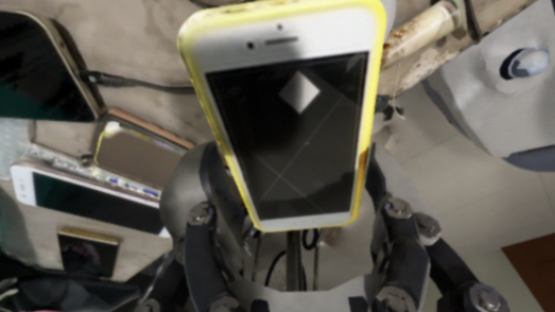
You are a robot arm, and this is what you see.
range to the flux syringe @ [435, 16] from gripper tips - 106 mm
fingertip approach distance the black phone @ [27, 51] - 46 mm
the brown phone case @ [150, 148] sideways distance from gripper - 123 mm left
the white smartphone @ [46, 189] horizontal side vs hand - left
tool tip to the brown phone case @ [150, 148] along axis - 53 mm
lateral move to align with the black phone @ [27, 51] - 158 mm left
